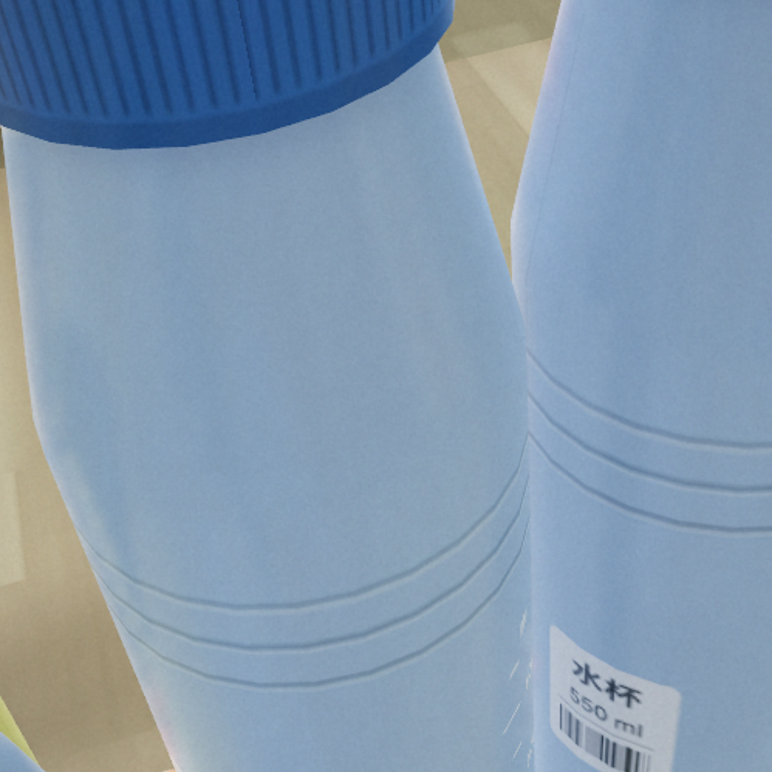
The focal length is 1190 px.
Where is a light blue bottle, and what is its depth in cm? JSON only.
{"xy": [283, 571], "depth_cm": 14.0}
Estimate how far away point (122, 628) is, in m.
0.169
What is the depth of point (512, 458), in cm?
15.4
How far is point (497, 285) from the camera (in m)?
0.142
